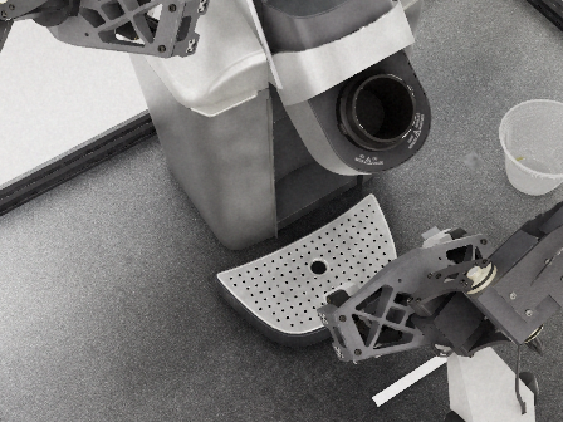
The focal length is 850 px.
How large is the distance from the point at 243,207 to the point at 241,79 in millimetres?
200

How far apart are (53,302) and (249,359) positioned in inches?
8.60

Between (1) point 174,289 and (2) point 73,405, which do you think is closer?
(2) point 73,405

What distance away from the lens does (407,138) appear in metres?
0.688

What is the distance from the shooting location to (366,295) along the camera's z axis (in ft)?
2.206

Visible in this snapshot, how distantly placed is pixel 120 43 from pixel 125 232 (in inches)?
15.75

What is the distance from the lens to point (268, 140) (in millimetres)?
762

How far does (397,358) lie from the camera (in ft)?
2.812

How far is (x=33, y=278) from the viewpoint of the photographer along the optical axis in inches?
35.73

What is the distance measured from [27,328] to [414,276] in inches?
16.88

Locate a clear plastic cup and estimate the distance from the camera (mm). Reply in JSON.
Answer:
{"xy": [556, 152], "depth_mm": 954}

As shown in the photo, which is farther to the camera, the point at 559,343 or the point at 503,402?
the point at 559,343

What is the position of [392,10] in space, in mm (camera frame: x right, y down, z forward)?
(83, -149, 629)

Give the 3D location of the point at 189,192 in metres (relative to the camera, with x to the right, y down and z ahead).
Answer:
(-0.102, -0.020, 0.931)

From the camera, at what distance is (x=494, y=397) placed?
65.5cm

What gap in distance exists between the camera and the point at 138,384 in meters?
0.847

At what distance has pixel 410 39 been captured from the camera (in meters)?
0.646

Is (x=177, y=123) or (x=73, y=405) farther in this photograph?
(x=73, y=405)
